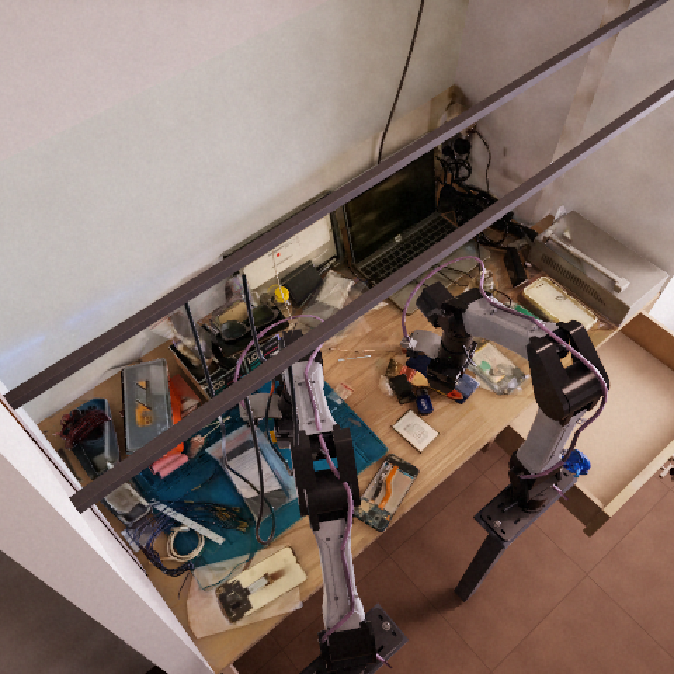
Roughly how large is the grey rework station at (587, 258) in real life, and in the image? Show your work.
True span ≈ 27.3 cm
Edge pixels: (546, 228), (646, 303)
Apparent span = sqrt((646 - 546)^2 + (303 - 228)^2) = 125 px
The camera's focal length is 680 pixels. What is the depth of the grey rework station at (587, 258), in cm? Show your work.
Distance = focal length * true span / apparent span = 680 * 27.3 / 125 = 148.5 cm
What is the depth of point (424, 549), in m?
2.016
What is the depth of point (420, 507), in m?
2.087
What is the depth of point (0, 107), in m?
0.949
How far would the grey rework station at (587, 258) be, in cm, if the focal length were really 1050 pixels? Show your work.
Distance = focal length * true span / apparent span = 1050 * 27.3 / 125 = 229.3 cm
